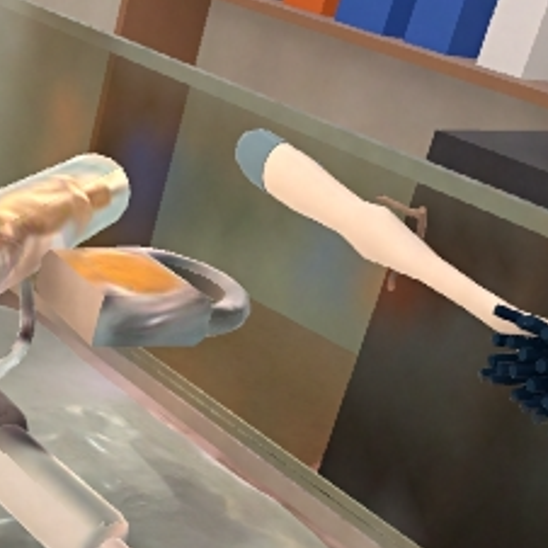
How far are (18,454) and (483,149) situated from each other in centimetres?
35.2

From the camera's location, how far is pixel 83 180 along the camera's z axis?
0.166 meters

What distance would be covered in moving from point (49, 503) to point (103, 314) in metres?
0.046

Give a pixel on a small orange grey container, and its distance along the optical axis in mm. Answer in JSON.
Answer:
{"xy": [153, 301], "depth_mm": 138}

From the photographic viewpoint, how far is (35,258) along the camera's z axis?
14.5 centimetres

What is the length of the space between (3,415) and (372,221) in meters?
0.124

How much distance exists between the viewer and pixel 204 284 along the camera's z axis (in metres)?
0.166

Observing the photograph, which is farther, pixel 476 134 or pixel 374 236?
pixel 476 134

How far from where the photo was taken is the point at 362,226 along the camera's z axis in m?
0.210

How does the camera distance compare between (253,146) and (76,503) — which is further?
(253,146)

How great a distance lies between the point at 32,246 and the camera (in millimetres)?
143

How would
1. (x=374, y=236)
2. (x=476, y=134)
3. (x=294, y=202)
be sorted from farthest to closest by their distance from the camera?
(x=476, y=134), (x=294, y=202), (x=374, y=236)

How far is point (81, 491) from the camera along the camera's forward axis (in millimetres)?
93

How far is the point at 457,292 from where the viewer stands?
19.0cm

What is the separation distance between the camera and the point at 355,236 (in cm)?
21.3

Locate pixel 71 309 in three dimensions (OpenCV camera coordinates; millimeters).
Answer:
(-30, 5, 138)

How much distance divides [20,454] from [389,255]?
12.2cm

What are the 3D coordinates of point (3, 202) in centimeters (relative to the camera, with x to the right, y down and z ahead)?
(-4.2, -1.1, 14.2)
